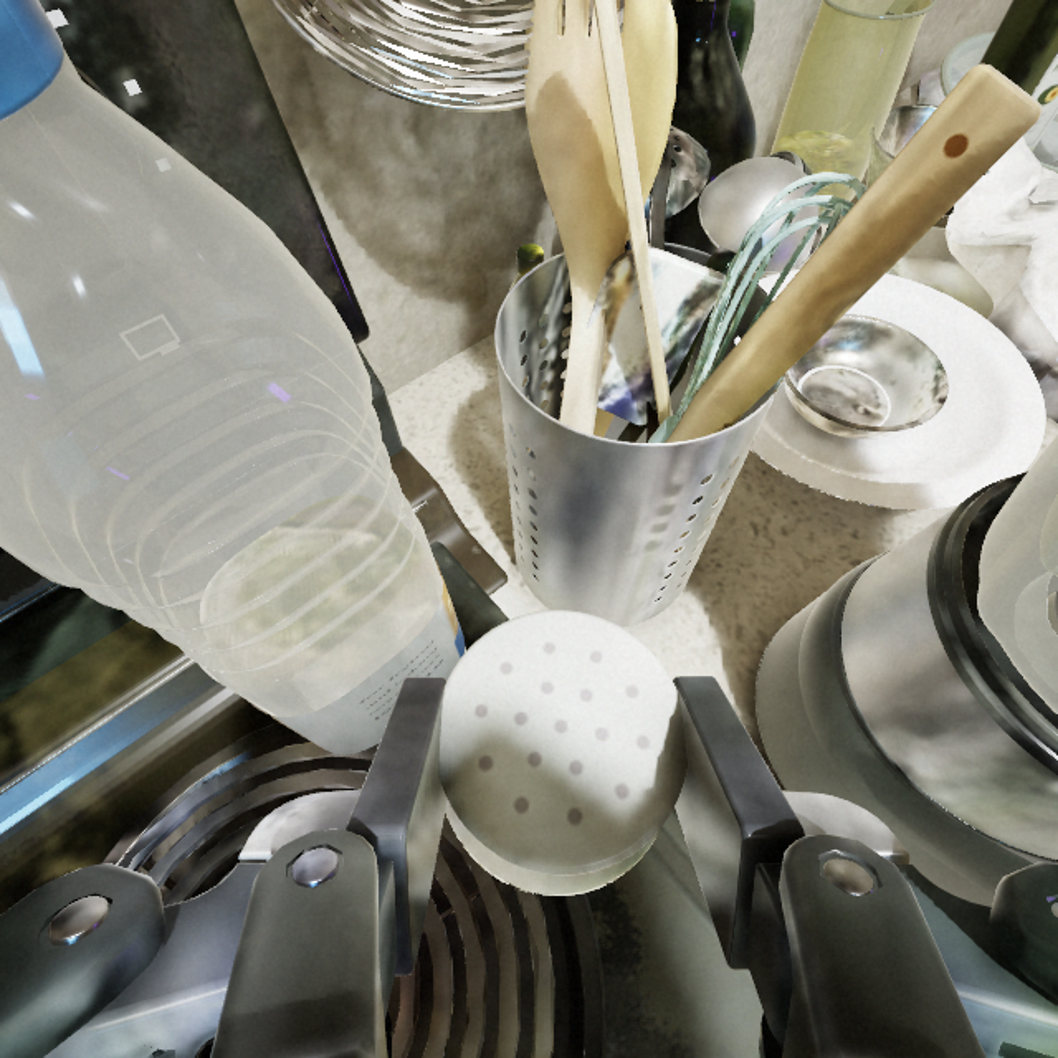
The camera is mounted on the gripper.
For the spice jar @ x=584, y=726, the width is 1.5 inches.
